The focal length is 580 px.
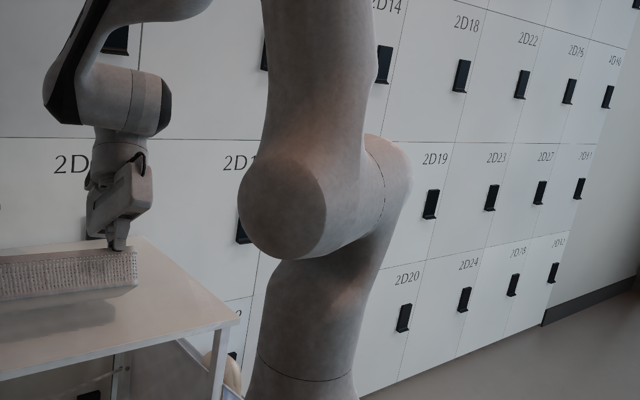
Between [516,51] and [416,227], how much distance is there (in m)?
0.715

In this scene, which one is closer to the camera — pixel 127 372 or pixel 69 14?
pixel 69 14

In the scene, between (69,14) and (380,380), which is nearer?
(69,14)

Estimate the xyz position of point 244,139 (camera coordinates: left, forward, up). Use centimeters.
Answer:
(18.3, 139.7, 14.7)

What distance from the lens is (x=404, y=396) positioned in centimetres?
219.8

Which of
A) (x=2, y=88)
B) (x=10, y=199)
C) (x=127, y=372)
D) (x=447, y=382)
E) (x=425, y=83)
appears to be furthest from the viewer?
(x=447, y=382)

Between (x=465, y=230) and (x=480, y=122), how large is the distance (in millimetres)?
426

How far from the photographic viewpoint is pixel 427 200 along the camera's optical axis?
1.969 m

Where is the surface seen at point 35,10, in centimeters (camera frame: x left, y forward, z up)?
(49.8, 101.7, 33.2)

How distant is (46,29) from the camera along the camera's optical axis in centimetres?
103.8

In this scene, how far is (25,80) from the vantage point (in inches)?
41.04

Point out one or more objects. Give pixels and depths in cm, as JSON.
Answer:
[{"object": "grey basket", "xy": [30, 295], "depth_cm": 80.7}]

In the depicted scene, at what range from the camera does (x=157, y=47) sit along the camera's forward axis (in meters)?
1.183

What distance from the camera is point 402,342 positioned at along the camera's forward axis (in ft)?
7.120

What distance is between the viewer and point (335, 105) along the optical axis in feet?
1.722

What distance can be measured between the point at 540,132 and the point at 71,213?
1845mm

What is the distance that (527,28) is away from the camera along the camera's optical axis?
2.040 metres

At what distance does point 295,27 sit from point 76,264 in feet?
1.754
